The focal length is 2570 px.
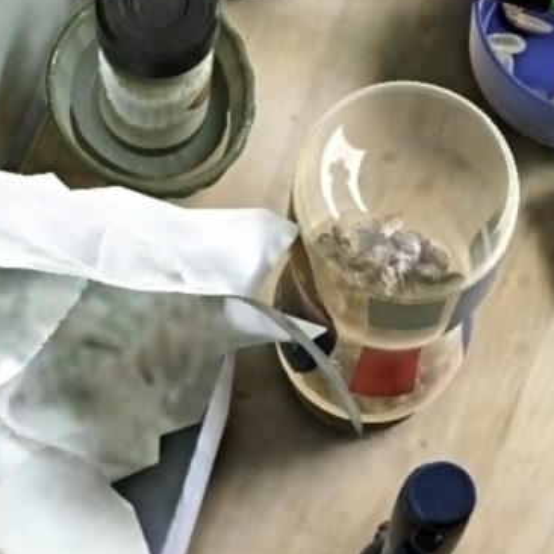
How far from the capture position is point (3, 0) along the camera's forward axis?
1.011m

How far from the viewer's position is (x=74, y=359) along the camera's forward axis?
904 mm

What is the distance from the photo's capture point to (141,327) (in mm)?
907

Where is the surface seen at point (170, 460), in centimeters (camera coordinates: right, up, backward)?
(-3.9, -6.7, -94.0)

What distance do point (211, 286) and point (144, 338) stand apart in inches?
1.19

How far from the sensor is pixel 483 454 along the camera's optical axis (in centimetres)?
109.0

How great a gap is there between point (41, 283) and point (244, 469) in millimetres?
213

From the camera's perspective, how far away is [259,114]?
114.3 cm

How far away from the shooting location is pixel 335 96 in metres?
1.149

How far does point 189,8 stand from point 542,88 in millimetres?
199

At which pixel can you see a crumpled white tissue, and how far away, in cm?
(53, 339), 89.2 cm

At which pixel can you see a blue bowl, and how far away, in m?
(497, 80), 1.117 m

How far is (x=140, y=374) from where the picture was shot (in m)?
0.926

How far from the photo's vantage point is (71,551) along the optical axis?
908 millimetres

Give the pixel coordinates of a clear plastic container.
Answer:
(441, 167)

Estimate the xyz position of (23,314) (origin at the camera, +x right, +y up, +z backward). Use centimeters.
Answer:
(-8.8, -1.3, -88.7)
